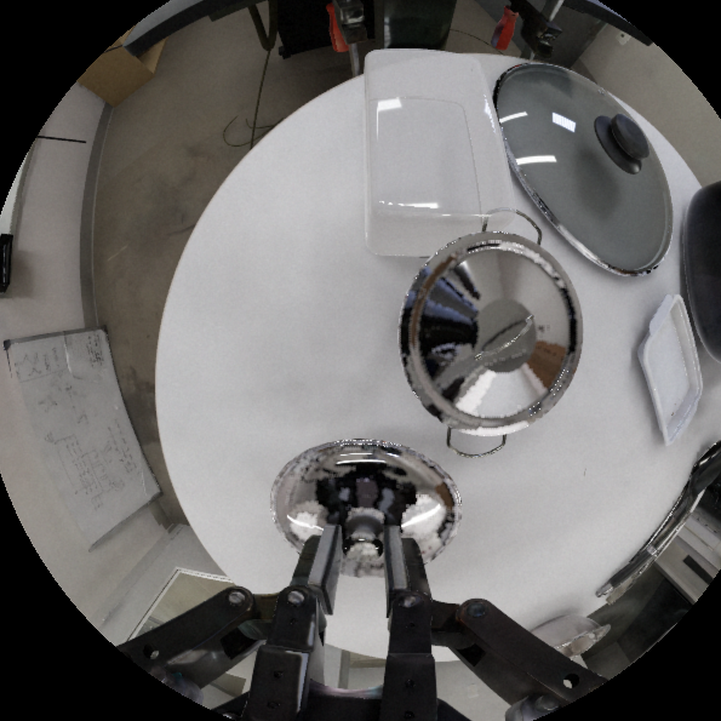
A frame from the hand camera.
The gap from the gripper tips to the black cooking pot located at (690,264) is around 0.399 metres.
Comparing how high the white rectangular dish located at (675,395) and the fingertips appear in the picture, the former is higher.
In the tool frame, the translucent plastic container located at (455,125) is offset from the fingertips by 0.047 metres right, 0.202 metres up and 0.030 metres forward.
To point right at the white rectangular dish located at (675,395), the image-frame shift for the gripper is up.
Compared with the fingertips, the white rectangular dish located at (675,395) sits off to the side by 0.358 metres right.
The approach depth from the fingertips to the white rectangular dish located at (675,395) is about 0.098 metres.
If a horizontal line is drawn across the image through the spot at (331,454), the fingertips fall below it.
